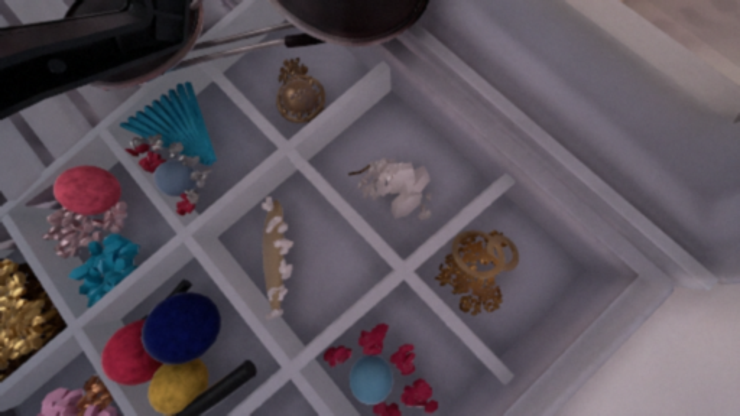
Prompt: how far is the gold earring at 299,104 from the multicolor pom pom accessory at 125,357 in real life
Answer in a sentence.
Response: As the crow flies, the multicolor pom pom accessory at 125,357 to the gold earring at 299,104 is 9.9 centimetres.

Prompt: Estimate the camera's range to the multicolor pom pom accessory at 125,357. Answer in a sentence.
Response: Along the camera's viewing axis, the multicolor pom pom accessory at 125,357 is 9.5 centimetres out.

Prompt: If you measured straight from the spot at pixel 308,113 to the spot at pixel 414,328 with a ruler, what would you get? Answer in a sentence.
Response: The estimated distance from the spot at pixel 414,328 to the spot at pixel 308,113 is 8.7 centimetres.

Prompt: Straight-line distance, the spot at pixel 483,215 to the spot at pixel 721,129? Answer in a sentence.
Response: The actual distance between the spot at pixel 483,215 and the spot at pixel 721,129 is close to 5.9 centimetres.

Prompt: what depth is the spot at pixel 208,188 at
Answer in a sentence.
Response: The camera sees the spot at pixel 208,188 at a depth of 12.1 centimetres.

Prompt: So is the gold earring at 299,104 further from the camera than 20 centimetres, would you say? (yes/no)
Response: no

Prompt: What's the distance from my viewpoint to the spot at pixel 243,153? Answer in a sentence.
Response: The scene depth at the spot at pixel 243,153 is 12.2 centimetres.

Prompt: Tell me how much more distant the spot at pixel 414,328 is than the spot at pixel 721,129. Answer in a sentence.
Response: Compared with the spot at pixel 721,129, the spot at pixel 414,328 is farther from the lens by 4.4 centimetres.

